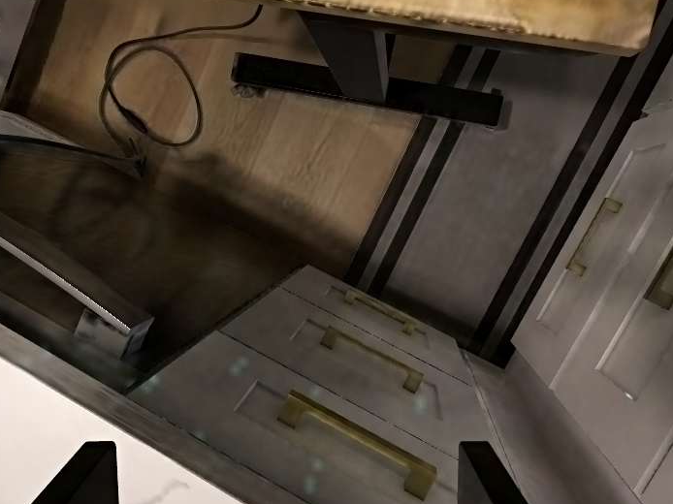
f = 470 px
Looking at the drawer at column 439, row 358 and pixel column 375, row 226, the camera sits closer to the drawer at column 439, row 358.
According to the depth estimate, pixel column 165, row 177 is 48.8 in from the camera.
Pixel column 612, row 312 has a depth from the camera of 28.0 in.
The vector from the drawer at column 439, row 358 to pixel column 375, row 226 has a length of 16.1 in.
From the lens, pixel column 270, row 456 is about 14.9 in away.
